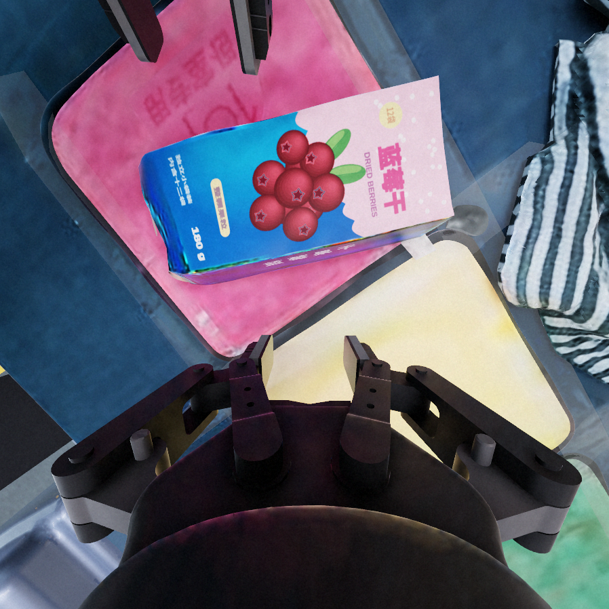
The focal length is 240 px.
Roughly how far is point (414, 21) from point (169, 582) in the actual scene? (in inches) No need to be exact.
14 in

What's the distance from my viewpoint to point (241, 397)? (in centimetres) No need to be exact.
8 cm

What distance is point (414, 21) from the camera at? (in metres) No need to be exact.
0.22 m

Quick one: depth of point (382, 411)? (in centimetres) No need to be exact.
7 cm

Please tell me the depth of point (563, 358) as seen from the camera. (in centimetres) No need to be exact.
25 cm

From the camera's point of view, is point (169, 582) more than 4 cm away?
no

